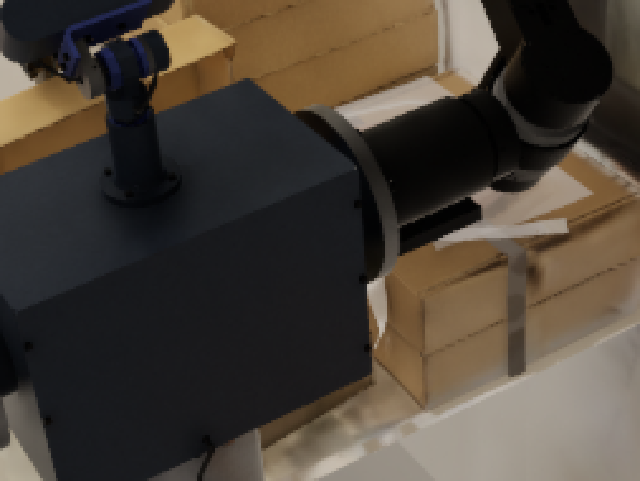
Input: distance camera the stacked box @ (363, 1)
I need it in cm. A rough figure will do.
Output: around 194 centimeters
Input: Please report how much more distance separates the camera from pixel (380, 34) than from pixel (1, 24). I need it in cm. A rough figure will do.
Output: around 90 centimeters
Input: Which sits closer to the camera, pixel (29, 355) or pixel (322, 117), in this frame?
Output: pixel (29, 355)
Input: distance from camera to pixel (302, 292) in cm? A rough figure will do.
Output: around 122 centimeters
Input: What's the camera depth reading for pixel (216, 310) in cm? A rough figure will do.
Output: around 118 centimeters
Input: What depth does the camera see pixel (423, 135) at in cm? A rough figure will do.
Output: around 130 centimeters
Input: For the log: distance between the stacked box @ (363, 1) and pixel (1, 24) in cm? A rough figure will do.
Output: around 92 centimeters
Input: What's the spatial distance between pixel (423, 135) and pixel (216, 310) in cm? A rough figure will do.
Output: around 26 centimeters
